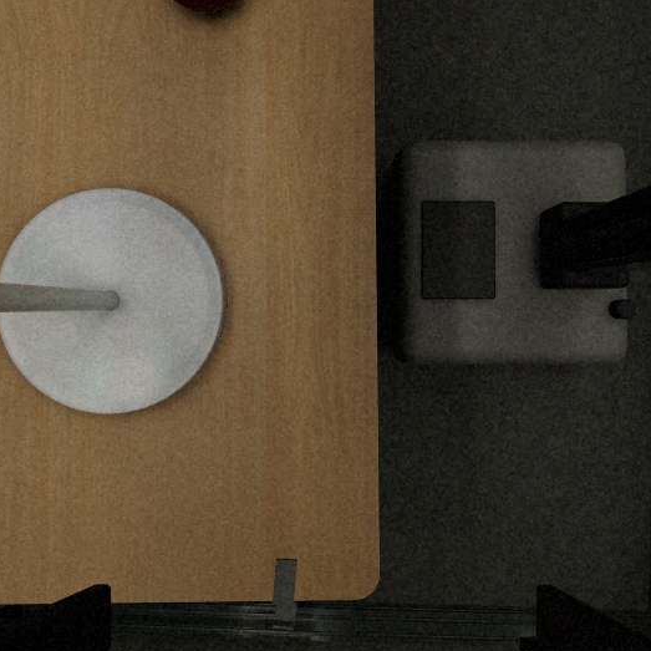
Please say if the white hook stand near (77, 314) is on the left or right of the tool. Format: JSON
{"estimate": "left"}

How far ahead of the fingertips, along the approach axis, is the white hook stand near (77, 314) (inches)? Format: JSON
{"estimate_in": 11.0}

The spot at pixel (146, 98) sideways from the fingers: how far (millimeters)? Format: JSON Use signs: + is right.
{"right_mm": -192}

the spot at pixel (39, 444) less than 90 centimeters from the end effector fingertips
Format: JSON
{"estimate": true}

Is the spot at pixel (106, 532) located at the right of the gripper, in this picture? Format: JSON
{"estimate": false}

